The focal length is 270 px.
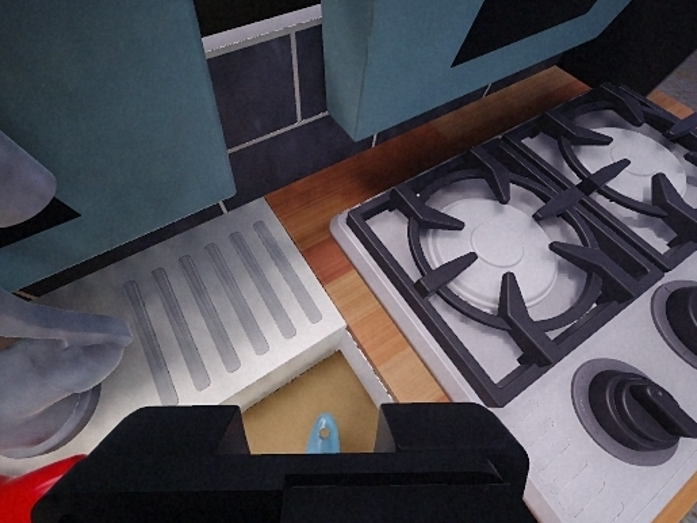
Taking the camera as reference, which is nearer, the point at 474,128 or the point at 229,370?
the point at 229,370

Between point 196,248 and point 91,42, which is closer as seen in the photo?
point 91,42

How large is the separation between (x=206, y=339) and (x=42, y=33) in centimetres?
13.4

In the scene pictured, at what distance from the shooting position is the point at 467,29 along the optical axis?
0.14m

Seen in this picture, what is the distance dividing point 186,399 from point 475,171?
0.23 meters

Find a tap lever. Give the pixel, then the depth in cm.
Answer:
[85,347], 9.9 cm

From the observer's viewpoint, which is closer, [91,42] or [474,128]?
[91,42]

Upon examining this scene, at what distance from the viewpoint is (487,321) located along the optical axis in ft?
0.47

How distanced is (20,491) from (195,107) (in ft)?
0.55

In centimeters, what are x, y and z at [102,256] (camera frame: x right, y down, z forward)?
(-15.6, -0.2, 15.5)

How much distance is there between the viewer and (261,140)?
6.49 inches

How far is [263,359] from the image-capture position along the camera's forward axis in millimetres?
146

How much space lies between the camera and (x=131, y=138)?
8.5cm

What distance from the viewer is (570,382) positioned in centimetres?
14.7

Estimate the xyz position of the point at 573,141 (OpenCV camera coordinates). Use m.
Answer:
(0.158, -0.083, 0.216)

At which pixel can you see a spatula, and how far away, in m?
(313, 446), 0.126 m

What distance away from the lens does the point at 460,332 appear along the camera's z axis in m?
0.15

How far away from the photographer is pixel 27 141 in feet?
0.23

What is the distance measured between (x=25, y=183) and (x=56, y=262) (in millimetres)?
79
